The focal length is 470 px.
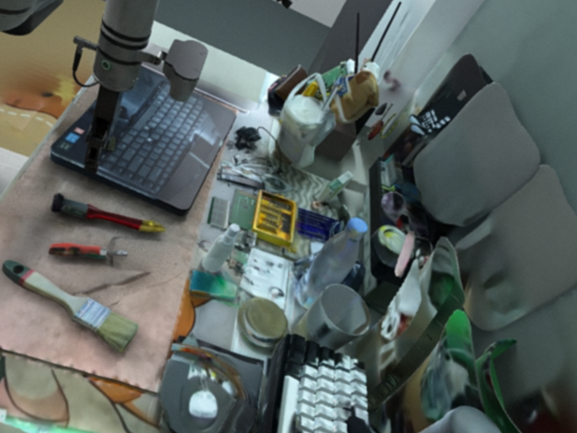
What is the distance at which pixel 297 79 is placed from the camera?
1.159m

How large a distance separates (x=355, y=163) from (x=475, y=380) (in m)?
0.680

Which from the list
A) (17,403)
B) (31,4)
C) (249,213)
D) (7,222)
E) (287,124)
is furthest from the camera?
(287,124)

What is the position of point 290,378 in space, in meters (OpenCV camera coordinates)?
(0.002, 0.215, 0.635)

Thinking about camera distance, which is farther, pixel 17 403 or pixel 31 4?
pixel 17 403

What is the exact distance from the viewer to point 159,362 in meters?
0.637

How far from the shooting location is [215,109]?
3.324 feet

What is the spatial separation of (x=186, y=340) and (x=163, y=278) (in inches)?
4.51

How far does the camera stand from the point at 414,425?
24.43 inches

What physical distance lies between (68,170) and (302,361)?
487 mm

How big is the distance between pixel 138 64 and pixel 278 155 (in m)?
0.494

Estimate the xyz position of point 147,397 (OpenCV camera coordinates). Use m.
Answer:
(-0.181, 0.232, 0.605)

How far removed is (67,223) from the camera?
708mm

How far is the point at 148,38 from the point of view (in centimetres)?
56.7

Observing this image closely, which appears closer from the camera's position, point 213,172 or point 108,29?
point 108,29

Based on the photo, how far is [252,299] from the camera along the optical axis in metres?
0.759

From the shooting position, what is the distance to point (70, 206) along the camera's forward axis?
2.316 feet
